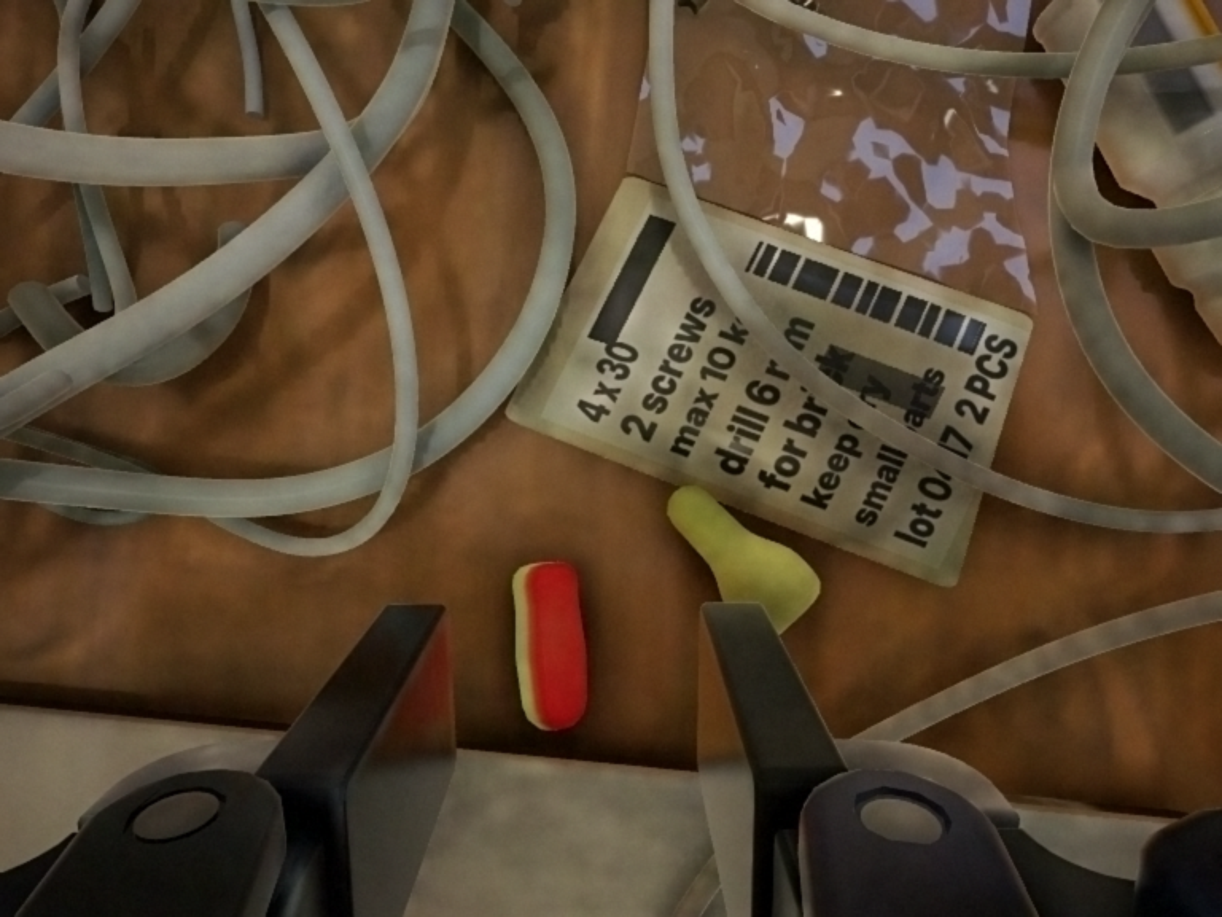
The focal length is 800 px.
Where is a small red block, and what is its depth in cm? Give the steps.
Location: (560, 656)
Edges: (544, 562), (556, 730)
Apparent size = √((556 − 544)² + (730 − 562)²) = 168 px
Physical size ≈ 2.6 cm
Distance = focal length × physical size ÷ apparent size = 800 × 2.6 ÷ 168 = 12.4 cm
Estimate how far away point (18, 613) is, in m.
0.140
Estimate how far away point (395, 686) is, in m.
0.071
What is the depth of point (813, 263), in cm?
13.6
